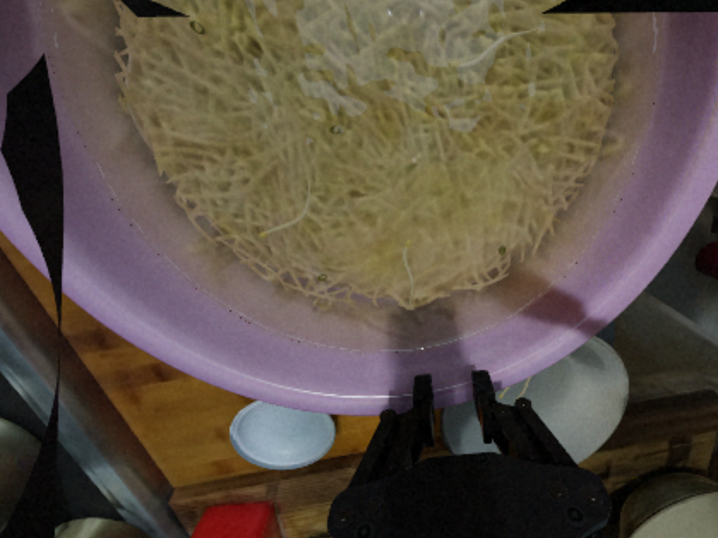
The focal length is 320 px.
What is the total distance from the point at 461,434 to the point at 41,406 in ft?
1.193

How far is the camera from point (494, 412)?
0.418 ft

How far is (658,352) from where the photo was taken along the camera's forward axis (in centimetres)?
35.2

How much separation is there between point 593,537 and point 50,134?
0.498 ft

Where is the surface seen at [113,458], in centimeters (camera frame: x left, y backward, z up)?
(21.7, -37.1, -18.3)

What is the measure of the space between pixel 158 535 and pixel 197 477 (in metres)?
0.067

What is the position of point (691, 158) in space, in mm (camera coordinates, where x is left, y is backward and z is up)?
(-167, -124, 55)

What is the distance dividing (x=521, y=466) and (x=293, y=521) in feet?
1.262

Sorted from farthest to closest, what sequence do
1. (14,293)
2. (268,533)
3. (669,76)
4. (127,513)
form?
(127,513) → (268,533) → (14,293) → (669,76)

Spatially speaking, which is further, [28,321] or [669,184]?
[28,321]

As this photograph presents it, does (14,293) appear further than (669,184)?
Yes

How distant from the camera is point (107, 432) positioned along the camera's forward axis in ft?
1.218

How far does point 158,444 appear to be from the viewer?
1.273 feet

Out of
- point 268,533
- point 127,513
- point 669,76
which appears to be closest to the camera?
point 669,76

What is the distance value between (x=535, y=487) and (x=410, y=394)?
10.2cm

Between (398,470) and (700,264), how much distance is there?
1.519 m

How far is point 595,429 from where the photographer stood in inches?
10.13

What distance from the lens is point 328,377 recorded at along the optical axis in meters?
0.205

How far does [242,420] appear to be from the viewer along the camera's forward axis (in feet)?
1.110

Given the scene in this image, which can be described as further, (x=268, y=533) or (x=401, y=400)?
(x=268, y=533)

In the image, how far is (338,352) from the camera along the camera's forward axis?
22.3cm

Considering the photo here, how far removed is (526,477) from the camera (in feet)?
0.314

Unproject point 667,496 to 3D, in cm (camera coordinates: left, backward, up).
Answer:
(-32.5, -25.9, -23.8)
